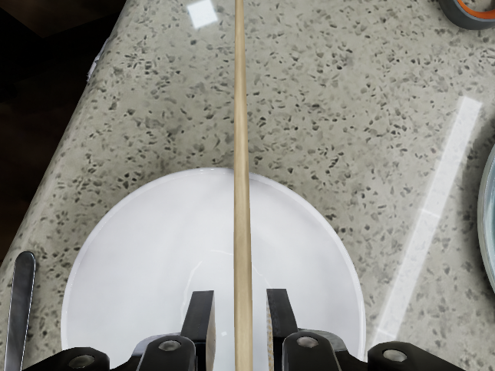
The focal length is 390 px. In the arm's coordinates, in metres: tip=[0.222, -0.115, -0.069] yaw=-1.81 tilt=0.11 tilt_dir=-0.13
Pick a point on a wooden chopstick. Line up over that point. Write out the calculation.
Wooden chopstick: pixel (242, 211)
Spot straight below the gripper: (242, 301)
Gap right in the image: about 0.000 m
Gap up in the image: about 0.035 m
Image right, in the arm's axes = (cos(yaw), sin(yaw)) = (cos(-1.81), sin(-1.81)) = (-0.237, -0.972)
Image up, in the arm's axes = (-sin(yaw), cos(yaw)) = (0.972, -0.237)
Move = gap right * image right + gap up * image up = 0.000 * (-0.237, -0.972) + 0.035 * (0.972, -0.237) = (0.034, -0.008) m
Target = tip + move = (0.222, -0.115) + (0.034, -0.008) = (0.256, -0.123) m
Length of the move = sqrt(0.034^2 + (-0.008)^2) = 0.035 m
Lined up already (within 0.02 m)? 0.035 >= 0.02, so no
